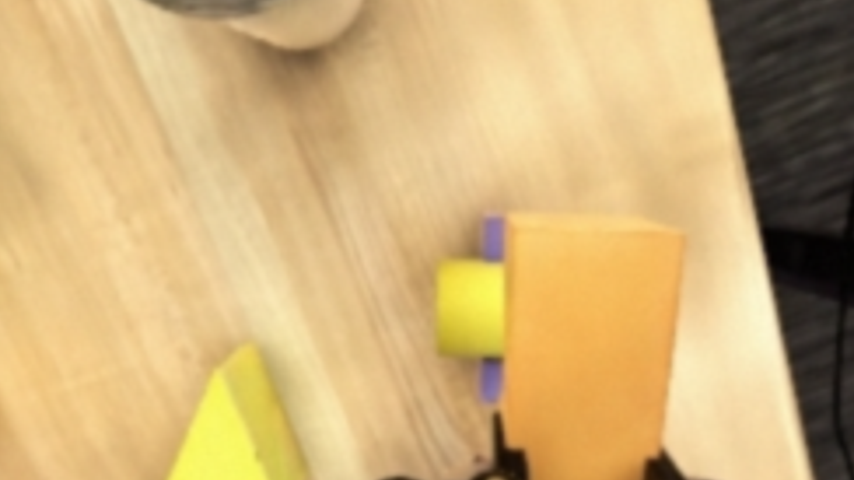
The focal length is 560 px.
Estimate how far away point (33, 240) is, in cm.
26.0
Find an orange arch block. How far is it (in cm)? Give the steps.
Position in the image: (593, 408)
Opposite edges: (504, 368), (671, 375)
Size in pixels = √((671 − 504)² + (375 − 368)²) = 167 px
Real size ≈ 3.9 cm
Distance = focal length × real size / size in pixels = 560 × 3.9 / 167 = 13.1 cm
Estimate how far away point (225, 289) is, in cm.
26.3
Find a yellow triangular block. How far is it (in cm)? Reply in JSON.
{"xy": [225, 443], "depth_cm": 23.8}
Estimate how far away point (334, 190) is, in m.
0.252
